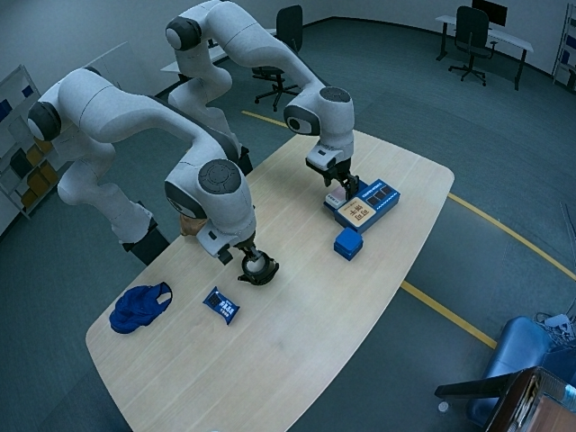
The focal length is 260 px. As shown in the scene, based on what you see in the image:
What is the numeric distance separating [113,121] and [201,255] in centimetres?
54.3

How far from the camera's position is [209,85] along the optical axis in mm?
818

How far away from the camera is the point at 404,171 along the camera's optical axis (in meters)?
0.921

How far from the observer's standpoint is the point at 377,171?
3.088 ft

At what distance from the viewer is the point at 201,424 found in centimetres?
50.4

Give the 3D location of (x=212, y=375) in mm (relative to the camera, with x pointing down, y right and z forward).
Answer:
(422, -198, 589)

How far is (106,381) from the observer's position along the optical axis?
1.910ft

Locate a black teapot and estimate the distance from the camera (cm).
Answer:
[253, 273], 70.6 cm

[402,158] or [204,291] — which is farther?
[402,158]

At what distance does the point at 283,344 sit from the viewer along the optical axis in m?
0.623

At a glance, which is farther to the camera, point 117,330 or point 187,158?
point 117,330

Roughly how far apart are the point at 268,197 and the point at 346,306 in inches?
18.62

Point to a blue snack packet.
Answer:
(220, 302)

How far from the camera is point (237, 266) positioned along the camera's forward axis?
2.583 feet

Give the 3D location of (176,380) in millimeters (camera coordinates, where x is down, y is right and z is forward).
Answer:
(454, -307, 585)

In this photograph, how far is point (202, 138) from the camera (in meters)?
0.487

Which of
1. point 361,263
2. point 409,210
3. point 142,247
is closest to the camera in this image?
point 361,263

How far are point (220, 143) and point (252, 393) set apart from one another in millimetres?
589

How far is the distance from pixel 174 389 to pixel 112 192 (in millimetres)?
654

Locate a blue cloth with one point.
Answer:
(144, 300)

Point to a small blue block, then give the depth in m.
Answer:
(349, 238), 0.720 m
